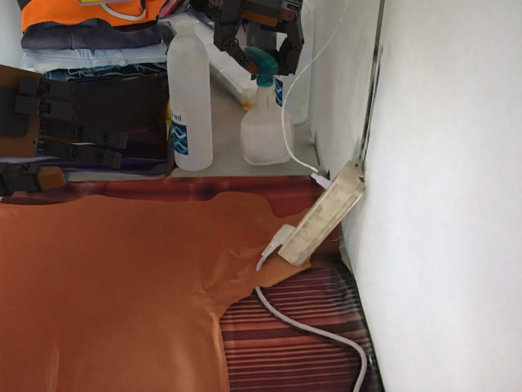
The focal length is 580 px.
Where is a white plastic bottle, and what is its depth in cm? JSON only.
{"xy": [191, 100], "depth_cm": 105.5}
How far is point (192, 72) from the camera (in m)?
1.02
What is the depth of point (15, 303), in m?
0.84
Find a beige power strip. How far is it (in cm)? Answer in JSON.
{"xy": [346, 188], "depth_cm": 79.2}
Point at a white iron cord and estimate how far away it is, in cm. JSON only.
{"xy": [360, 379], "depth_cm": 74.4}
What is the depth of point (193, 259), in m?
0.93
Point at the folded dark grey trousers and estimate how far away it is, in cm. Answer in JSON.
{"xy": [90, 36], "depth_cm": 124.1}
